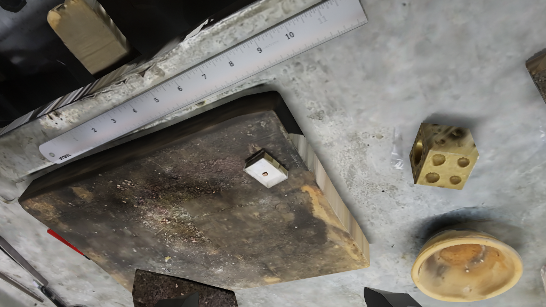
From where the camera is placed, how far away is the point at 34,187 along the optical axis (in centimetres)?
41.4

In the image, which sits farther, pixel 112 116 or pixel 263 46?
pixel 112 116

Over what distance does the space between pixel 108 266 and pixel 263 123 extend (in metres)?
0.287

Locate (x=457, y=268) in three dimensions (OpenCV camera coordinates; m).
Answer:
(0.189, 0.118, 0.427)

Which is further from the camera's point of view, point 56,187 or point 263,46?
point 56,187

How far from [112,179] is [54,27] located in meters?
0.139

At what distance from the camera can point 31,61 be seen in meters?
0.607

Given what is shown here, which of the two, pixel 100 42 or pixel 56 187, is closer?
pixel 100 42

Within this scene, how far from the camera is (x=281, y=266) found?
435mm

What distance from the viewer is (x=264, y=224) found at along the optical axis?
39.3 cm

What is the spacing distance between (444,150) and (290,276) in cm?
22.0

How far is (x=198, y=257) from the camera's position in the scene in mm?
443

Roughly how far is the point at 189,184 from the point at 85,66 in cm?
13.9

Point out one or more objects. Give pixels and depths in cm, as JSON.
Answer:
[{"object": "small white box", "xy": [250, 167], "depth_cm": 33.5}, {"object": "large dark block", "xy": [211, 227], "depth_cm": 40.8}, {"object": "wooden bench pin", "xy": [71, 23], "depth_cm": 34.4}, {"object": "brass dapping block", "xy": [446, 157], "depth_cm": 30.8}, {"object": "long silver steel tweezers", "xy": [15, 256], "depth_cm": 53.3}, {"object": "cream-yellow bowl", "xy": [472, 275], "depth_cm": 42.2}]

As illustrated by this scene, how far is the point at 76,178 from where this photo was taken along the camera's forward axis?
384mm

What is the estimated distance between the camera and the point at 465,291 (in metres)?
0.419

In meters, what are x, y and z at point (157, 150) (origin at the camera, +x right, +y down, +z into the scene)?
(-0.097, -0.002, 0.348)

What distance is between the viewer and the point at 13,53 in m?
0.603
